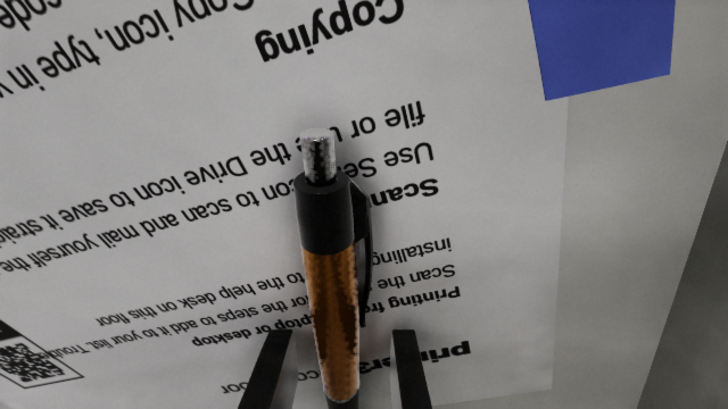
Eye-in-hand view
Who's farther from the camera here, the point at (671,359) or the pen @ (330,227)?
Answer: The point at (671,359)
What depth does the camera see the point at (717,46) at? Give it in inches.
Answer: About 2.1 in
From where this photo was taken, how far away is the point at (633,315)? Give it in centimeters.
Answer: About 9.1 cm
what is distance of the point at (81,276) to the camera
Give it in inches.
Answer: About 3.3 in
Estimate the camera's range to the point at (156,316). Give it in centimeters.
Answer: About 9.2 cm
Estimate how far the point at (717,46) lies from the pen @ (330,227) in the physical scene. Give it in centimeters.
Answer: About 7.6 cm
